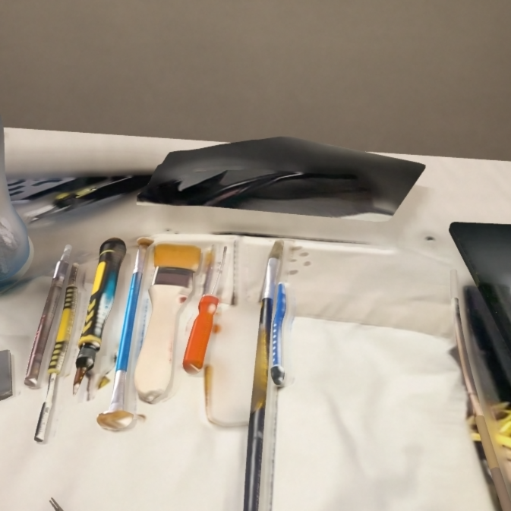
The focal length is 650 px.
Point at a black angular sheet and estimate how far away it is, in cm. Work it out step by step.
Location: (321, 188)
Endpoints: (156, 167), (414, 184)
Size in pixels = sqrt((414 - 156)**2 + (184 - 167)**2) = 259 px
Real size ~ 21.1 cm
Depth = focal length * real size / size in pixels = 650 * 21.1 / 259 = 53.0 cm
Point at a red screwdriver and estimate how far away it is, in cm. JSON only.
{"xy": [194, 342], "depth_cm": 40.4}
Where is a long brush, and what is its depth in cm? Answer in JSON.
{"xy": [255, 427], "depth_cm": 36.3}
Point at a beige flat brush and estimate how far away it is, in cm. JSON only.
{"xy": [161, 326], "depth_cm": 41.8}
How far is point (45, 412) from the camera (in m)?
0.36
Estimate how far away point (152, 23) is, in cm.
72.0
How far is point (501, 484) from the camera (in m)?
0.36
